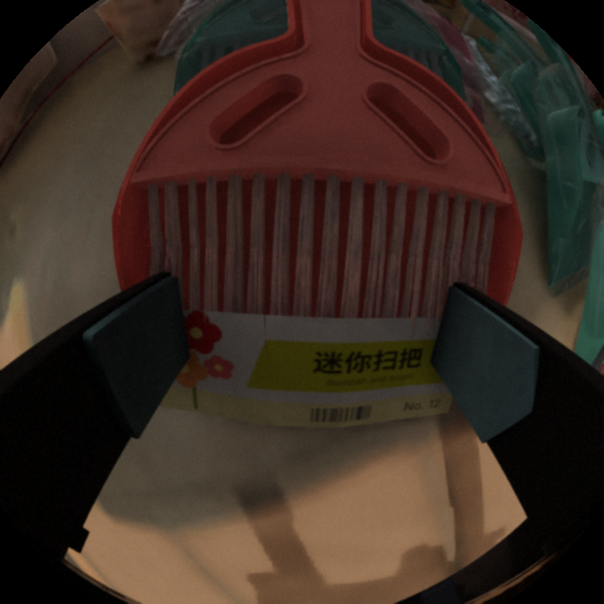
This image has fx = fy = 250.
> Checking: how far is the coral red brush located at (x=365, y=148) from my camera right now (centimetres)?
5.5
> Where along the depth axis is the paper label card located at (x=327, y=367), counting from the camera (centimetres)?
7.5
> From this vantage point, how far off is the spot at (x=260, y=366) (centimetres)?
7.6
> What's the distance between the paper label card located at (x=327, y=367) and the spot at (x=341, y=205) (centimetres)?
5.2
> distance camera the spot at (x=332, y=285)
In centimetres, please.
7.2
